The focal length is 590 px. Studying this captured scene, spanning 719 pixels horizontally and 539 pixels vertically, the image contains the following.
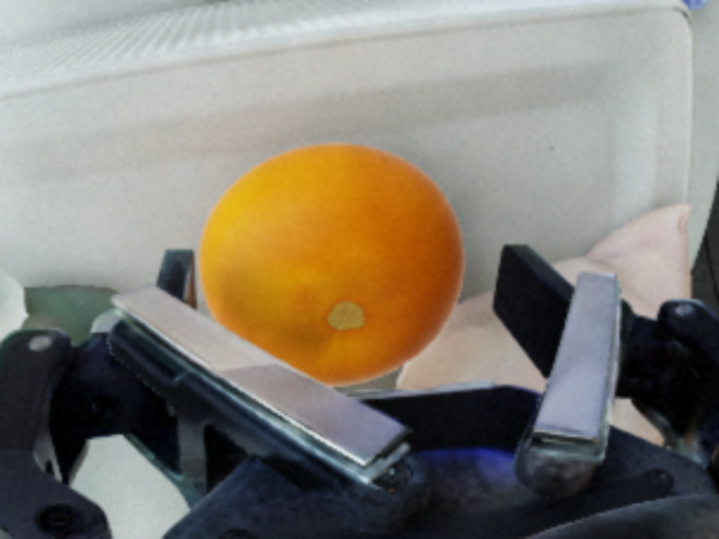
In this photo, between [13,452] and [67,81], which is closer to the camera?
[13,452]

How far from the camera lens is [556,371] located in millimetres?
91

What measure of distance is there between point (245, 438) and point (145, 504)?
9.2 centimetres

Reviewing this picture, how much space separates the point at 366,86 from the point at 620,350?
0.387 feet

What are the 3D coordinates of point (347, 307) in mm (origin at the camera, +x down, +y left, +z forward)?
(10, 3, 160)

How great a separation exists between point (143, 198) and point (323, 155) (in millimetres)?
69

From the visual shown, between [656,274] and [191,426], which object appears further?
[656,274]

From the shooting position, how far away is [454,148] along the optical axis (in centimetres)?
20.3

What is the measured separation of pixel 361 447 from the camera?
73 millimetres

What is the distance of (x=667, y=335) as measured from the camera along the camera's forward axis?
12.6 cm

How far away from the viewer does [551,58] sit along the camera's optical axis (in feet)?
0.626

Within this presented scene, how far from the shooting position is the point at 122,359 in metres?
0.102

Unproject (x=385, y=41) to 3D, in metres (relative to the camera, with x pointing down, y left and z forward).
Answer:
(-0.071, -0.010, 0.177)

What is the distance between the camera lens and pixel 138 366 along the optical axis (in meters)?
0.098

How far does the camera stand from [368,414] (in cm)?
7.9

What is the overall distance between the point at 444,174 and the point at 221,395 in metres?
0.141

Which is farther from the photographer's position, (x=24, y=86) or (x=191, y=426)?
(x=24, y=86)
